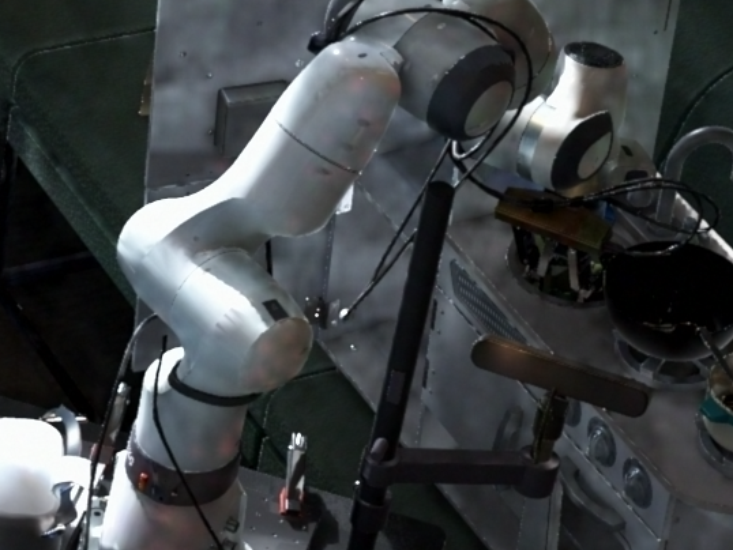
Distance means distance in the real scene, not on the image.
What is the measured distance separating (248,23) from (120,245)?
27.65 inches

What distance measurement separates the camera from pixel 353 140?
12.515 feet

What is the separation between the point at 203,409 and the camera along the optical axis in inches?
154.23

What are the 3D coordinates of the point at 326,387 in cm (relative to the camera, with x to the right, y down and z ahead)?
(-5.2, 14.5, 491.5)

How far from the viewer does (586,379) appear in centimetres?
358.4

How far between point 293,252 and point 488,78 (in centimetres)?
103.0

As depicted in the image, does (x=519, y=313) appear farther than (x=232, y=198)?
Yes

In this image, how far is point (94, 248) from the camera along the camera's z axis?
528.5 cm

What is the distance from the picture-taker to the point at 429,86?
3845 millimetres

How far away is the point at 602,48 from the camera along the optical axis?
4.290 meters

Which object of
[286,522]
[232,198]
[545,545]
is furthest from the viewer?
[545,545]

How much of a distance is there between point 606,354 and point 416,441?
19.14 inches

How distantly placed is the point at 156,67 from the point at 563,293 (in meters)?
0.560

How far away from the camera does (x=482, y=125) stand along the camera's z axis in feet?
12.674

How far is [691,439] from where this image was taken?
14.016ft

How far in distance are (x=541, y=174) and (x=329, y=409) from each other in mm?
749

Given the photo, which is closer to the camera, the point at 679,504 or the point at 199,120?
the point at 679,504

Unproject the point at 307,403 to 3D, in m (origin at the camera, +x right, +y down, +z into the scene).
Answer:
(-0.076, 0.165, 4.884)

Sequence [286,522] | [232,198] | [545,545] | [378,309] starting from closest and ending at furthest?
[232,198] → [286,522] → [545,545] → [378,309]

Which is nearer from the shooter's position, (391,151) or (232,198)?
(232,198)

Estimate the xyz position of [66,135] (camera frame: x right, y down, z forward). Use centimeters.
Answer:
(-41.8, -19.4, 529.8)

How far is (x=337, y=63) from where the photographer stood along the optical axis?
380.9 cm

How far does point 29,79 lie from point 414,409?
87.9 centimetres
